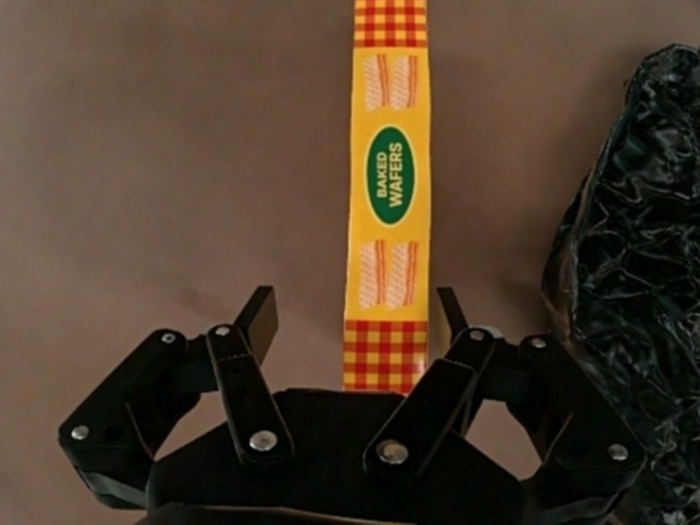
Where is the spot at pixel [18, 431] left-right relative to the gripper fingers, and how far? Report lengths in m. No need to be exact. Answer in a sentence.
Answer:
The off-center distance of the spot at pixel [18, 431] from the gripper centerline is 0.37 meters left.
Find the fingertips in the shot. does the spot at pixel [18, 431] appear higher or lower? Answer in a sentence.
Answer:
In the shot, the spot at pixel [18, 431] appears lower than the fingertips.
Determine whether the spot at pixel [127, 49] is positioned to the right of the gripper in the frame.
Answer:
no
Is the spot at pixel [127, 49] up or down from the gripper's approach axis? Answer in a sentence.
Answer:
In gripper coordinates, pointing straight at the spot at pixel [127, 49] requires the gripper to move up.
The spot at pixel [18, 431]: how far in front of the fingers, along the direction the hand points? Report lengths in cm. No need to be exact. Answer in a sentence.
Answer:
The remaining forward travel before the fingers are even with the spot at pixel [18, 431] is 1 centimeter.
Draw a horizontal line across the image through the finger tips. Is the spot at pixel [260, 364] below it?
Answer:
Yes.
